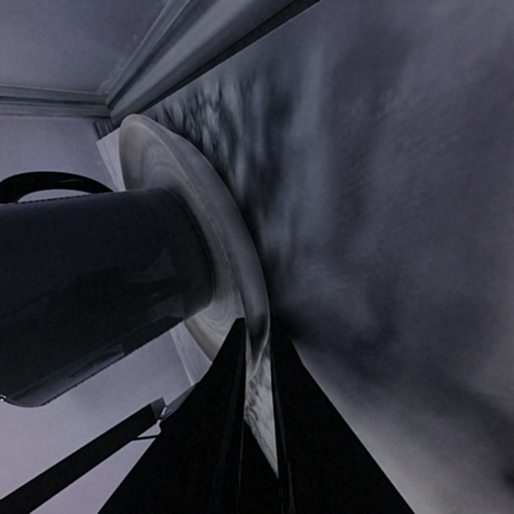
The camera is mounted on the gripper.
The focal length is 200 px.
Q1. Find the left/right offset of the gray mug at (146,242) relative to the tips of the gripper.
Options: 5.1 centimeters to the right | 5.1 centimeters to the left
A1. 5.1 centimeters to the left

Q2. Along the approach axis, how far is the gray mug at (146,242) ahead of the jaws?
A2. 1.7 centimeters

